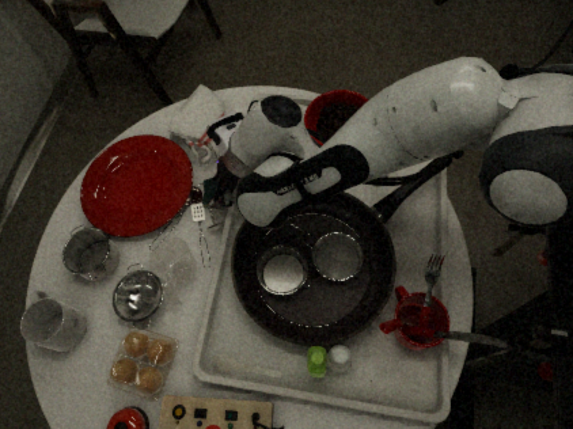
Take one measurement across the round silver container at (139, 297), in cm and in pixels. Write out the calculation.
Real size ≈ 9.2 cm
Edge pixels: (116, 284), (157, 308)
Size in pixels = √((157 - 116)² + (308 - 284)²) = 48 px
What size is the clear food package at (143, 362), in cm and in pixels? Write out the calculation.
Real size ≈ 9.9 cm
Edge pixels: (117, 353), (169, 372)
Size in pixels = √((169 - 117)² + (372 - 353)²) = 55 px
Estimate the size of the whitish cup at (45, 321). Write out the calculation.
Real size ≈ 12.2 cm
Edge pixels: (24, 311), (82, 340)
Size in pixels = √((82 - 24)² + (340 - 311)²) = 65 px
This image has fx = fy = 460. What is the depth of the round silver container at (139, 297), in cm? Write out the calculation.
Depth = focal length · real size / size in pixels = 460 · 9.2 / 48 = 88.2 cm
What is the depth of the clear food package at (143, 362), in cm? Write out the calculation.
Depth = focal length · real size / size in pixels = 460 · 9.9 / 55 = 82.8 cm
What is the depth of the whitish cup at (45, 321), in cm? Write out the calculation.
Depth = focal length · real size / size in pixels = 460 · 12.2 / 65 = 86.3 cm
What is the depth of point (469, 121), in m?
0.49
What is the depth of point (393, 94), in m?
0.56
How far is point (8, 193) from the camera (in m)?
1.88
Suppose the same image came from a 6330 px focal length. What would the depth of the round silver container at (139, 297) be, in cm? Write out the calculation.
Depth = focal length · real size / size in pixels = 6330 · 9.2 / 48 = 1213.2 cm
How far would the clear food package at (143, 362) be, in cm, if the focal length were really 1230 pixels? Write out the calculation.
Depth = focal length · real size / size in pixels = 1230 · 9.9 / 55 = 221.4 cm
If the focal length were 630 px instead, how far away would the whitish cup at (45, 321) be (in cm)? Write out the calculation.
Depth = focal length · real size / size in pixels = 630 · 12.2 / 65 = 118.2 cm
